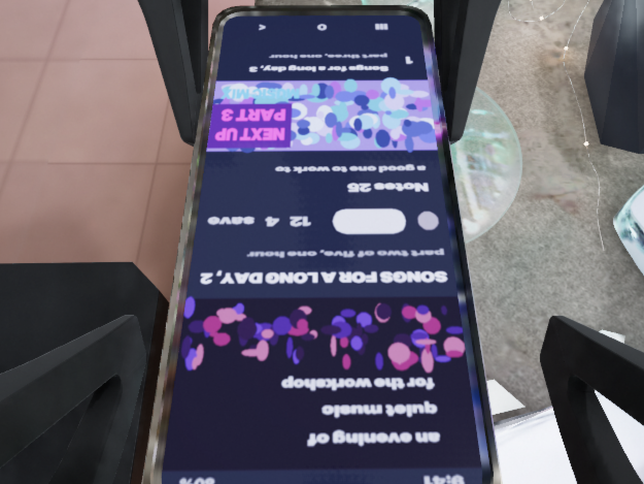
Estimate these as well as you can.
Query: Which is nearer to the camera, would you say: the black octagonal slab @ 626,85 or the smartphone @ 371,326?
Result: smartphone
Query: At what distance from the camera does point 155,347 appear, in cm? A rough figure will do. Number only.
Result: 93
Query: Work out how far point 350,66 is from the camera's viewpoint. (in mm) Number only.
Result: 158
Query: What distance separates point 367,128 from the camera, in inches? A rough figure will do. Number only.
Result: 6
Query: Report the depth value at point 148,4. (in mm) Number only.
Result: 127
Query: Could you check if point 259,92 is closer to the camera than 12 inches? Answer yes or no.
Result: Yes.
